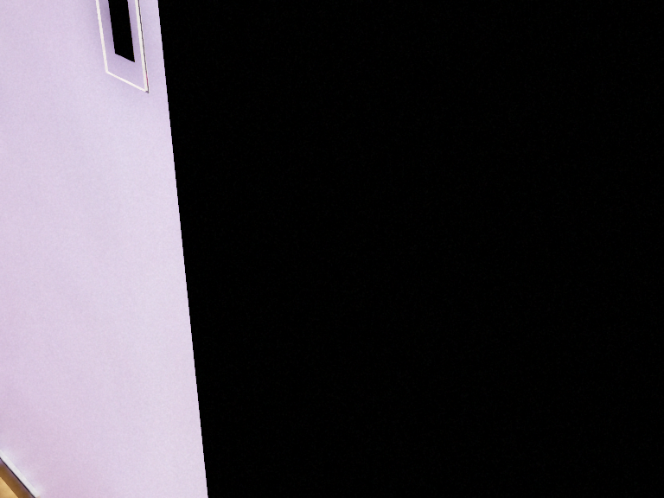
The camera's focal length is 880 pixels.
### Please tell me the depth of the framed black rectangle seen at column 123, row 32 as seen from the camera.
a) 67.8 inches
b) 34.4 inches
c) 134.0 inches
b

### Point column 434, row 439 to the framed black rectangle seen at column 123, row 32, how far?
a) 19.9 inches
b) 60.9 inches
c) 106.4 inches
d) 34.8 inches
a

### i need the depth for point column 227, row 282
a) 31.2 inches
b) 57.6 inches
a

